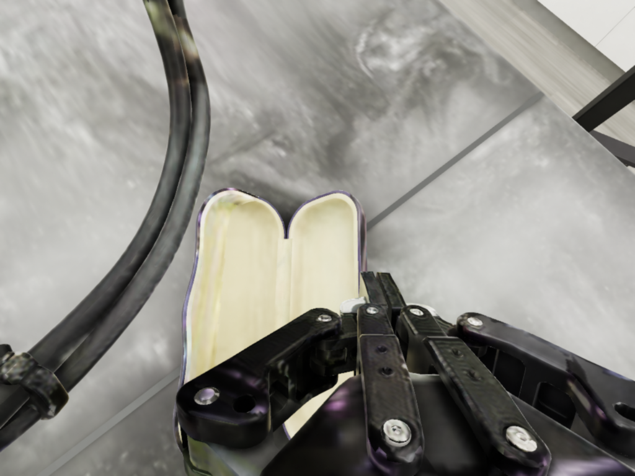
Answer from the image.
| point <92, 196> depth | 0.243 metres. |
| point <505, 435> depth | 0.068 metres. |
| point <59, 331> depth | 0.056 metres. |
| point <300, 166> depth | 0.253 metres. |
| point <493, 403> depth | 0.075 metres. |
